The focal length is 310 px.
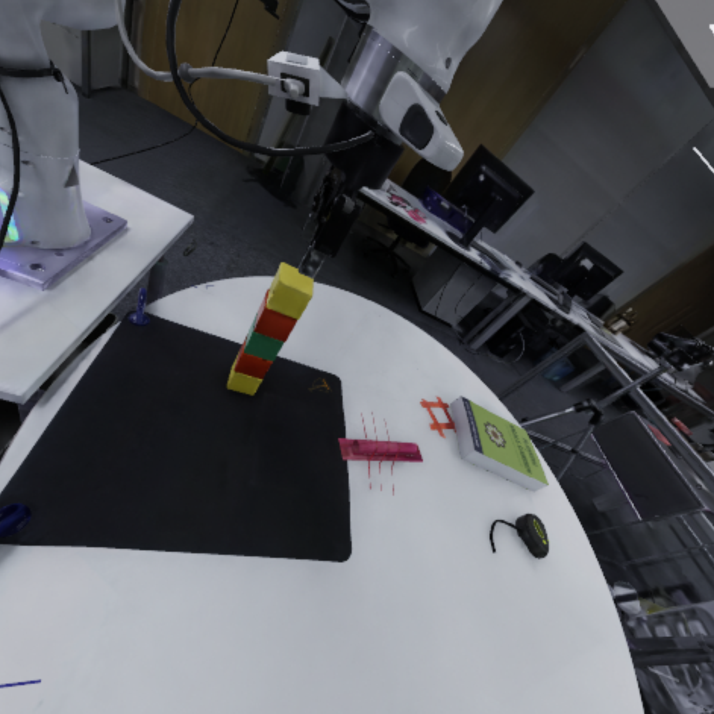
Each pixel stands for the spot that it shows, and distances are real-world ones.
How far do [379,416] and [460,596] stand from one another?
0.349 metres

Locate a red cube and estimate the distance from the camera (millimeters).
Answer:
(281, 331), 461 millimeters

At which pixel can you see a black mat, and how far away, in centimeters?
[143,410], 45.0 centimeters

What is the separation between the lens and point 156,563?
354mm

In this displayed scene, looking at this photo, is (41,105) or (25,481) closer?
(25,481)

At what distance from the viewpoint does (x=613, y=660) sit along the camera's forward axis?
62.3cm

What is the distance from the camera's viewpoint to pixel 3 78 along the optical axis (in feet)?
1.156

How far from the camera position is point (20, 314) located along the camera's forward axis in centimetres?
42.0

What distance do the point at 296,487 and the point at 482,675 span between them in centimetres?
39.0

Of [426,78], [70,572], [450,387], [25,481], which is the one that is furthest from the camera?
[450,387]

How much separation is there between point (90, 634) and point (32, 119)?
60.1 centimetres

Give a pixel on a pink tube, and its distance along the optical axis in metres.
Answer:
(363, 450), 0.596 metres

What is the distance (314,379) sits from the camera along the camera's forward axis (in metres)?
0.678

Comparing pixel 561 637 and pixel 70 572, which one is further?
pixel 561 637

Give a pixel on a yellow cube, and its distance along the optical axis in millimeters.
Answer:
(288,285), 407 millimeters

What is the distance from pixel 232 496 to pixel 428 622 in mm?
353

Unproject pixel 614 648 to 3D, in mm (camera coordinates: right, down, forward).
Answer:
(516, 588, 646)

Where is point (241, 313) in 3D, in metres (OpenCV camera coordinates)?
(-0.261, -0.097, 0.694)

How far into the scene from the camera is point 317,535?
18.47 inches

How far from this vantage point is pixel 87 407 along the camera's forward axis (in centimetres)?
41.4

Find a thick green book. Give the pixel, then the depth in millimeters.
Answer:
(514,454), 835 millimeters

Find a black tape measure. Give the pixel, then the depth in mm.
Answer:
(529, 535), 687 mm

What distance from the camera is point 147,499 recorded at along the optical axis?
1.264 feet
